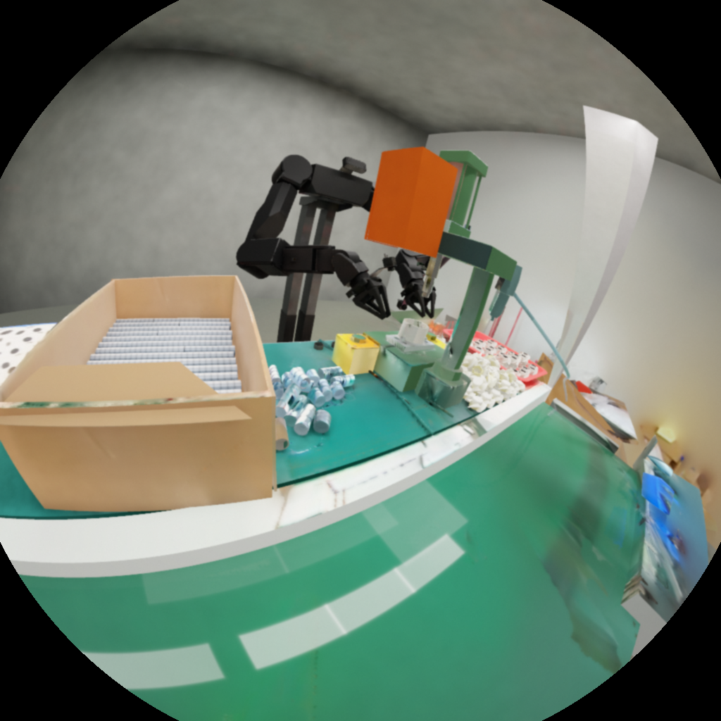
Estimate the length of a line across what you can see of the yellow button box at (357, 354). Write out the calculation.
Actual size ≈ 9.3 cm
Edge pixels: (332, 354), (378, 354)
Size in pixels = 378 − 332 = 46 px
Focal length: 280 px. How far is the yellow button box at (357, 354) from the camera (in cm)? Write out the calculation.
Distance = focal length × actual size / size in pixels = 280 × 9.3 / 46 = 56.6 cm
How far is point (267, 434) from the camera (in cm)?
21.5
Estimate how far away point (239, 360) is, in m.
0.436
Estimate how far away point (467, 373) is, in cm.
59.9
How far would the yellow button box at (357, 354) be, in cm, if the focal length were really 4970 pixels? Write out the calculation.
Distance = focal length × actual size / size in pixels = 4970 × 9.3 / 46 = 1004.8 cm
